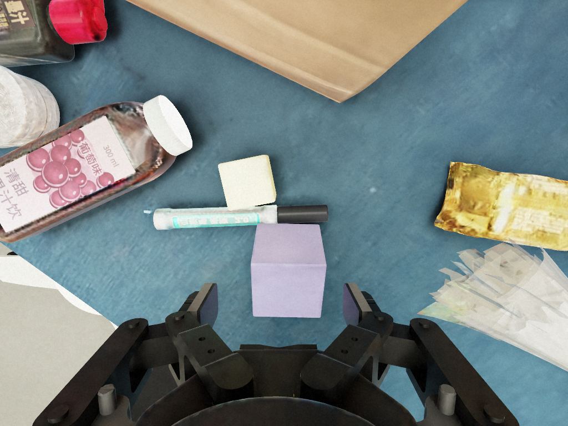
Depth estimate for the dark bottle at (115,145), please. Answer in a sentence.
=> The distance from the camera to the dark bottle at (115,145) is 204 mm.
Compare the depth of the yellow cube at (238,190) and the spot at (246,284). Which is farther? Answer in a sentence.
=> Ranking the yellow cube at (238,190) and the spot at (246,284) by depth, the farther comes out as the spot at (246,284).
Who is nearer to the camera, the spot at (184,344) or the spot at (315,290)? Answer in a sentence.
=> Checking the spot at (184,344) against the spot at (315,290), the one with less depth is the spot at (184,344).
